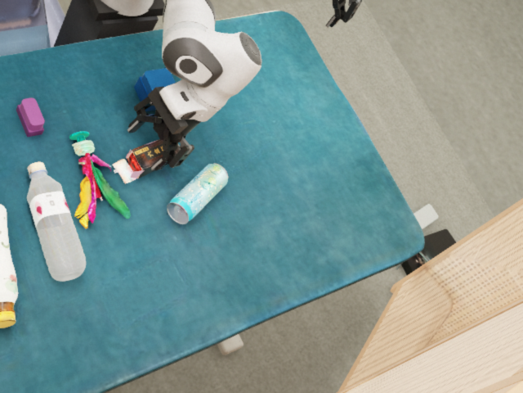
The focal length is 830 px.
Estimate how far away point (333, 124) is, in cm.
200.7
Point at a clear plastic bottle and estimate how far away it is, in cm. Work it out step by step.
Location: (49, 222)
Edge pixels: (36, 171), (72, 279)
Span in the image = √((72 - 36)² + (279 - 171)²) = 114 px
Real span ≈ 21.5 cm
Distance = focal length × real span / span in the image = 830 × 21.5 / 114 = 156.5 cm
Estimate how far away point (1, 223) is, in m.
1.458
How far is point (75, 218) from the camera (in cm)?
159.1
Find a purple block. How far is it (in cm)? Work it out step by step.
Location: (34, 123)
Edge pixels: (23, 99), (38, 135)
Span in the image = √((38 - 23)² + (135 - 99)²) = 39 px
Real span ≈ 7.5 cm
Distance = focal length × real span / span in the image = 830 × 7.5 / 39 = 159.6 cm
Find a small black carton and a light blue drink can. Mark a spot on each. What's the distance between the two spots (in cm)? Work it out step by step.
Small black carton: pixel (145, 151), depth ≈ 168.8 cm
Light blue drink can: pixel (212, 182), depth ≈ 170.0 cm
Difference across the image ≈ 15.1 cm
Depth difference = 170.0 - 168.8 = 1.2 cm
Total distance = √(difference across the image² + depth difference²) = √(15.1² + 1.2²) = 15.1 cm
